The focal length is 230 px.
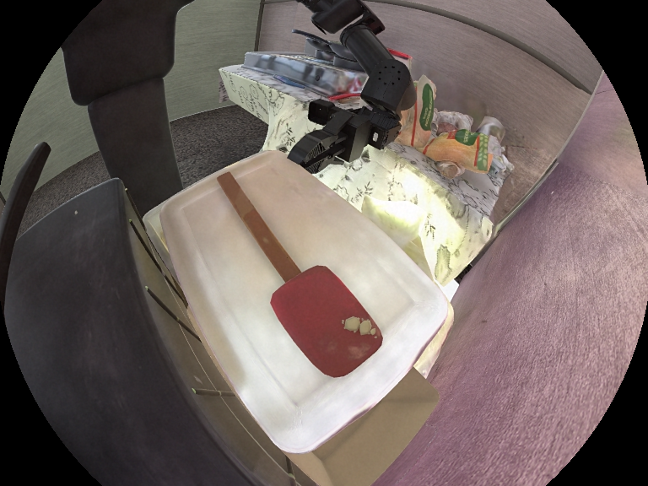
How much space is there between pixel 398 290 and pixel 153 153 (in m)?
0.55

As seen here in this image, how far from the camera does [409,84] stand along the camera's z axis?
1.050 ft

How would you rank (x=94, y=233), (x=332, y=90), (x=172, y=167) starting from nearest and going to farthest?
1. (x=94, y=233)
2. (x=172, y=167)
3. (x=332, y=90)

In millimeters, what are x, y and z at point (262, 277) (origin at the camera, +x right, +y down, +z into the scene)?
(-54, 30, 195)

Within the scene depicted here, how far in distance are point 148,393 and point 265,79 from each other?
1.04 meters

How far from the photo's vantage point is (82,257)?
13.1cm

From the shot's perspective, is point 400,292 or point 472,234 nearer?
point 400,292

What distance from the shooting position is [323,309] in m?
0.17

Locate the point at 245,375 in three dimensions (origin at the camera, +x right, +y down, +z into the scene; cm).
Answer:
(-5.9, 10.0, 14.5)

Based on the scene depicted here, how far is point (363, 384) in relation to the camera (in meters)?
0.14

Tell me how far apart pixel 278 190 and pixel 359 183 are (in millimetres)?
380

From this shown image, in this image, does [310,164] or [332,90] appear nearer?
[310,164]

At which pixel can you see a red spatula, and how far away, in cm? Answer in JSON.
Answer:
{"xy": [315, 332], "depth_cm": 16.1}

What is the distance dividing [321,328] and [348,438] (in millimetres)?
273

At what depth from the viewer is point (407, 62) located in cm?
40.9

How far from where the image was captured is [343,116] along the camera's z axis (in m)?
0.31

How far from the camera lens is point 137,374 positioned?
0.316ft

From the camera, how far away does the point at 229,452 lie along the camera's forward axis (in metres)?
0.09
